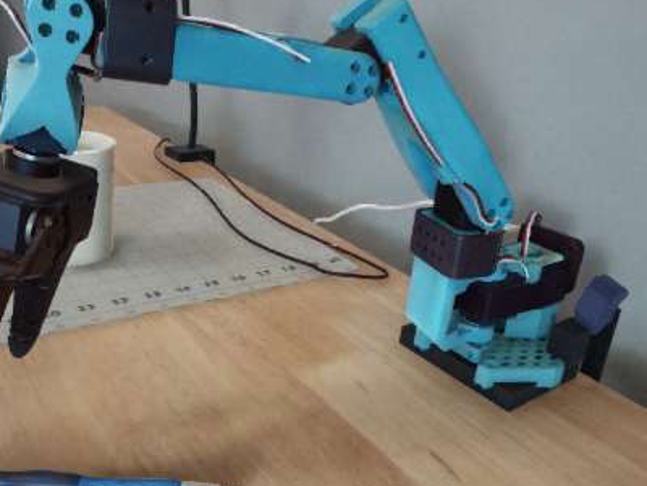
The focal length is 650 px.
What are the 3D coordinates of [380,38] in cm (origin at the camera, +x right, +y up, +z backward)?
(2.7, 9.7, -31.2)

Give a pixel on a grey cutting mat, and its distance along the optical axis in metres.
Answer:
(180, 268), 0.559 metres

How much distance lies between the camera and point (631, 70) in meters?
0.52

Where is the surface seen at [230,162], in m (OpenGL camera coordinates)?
(-0.153, 0.132, -1.076)

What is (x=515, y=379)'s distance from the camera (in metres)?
0.42

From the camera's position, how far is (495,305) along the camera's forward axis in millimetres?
420

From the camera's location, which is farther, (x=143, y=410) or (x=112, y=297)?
(x=112, y=297)

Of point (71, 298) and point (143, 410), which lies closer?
point (143, 410)

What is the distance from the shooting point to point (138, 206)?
697mm

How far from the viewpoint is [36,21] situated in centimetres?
24.9

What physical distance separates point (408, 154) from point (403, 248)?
0.38m

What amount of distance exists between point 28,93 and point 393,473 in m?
0.25

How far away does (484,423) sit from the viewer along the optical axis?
0.40 m

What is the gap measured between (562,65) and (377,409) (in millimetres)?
356

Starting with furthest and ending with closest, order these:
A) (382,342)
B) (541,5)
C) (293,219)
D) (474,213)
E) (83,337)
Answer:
(293,219)
(541,5)
(382,342)
(83,337)
(474,213)

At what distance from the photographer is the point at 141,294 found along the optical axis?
1.664ft

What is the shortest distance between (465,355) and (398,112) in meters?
0.18

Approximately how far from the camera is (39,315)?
32.5 centimetres
